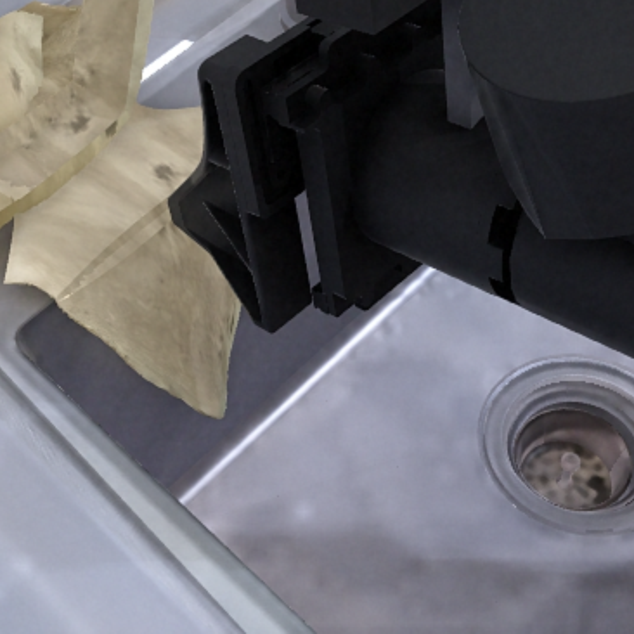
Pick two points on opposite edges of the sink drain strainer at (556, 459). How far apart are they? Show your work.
True span ≈ 6.6 cm
Opposite edges: (514, 459), (632, 459)
Span in pixels = 632 - 514 = 118 px
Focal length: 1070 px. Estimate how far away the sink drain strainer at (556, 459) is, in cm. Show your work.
Distance from the camera = focal length · true span / span in pixels = 1070 · 6.6 / 118 = 59.8 cm
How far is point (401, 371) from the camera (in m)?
0.647
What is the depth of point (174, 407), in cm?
56.1
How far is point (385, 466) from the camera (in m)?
0.614
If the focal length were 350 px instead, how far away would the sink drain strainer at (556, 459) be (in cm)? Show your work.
Distance from the camera = focal length · true span / span in pixels = 350 · 6.6 / 118 = 19.6 cm
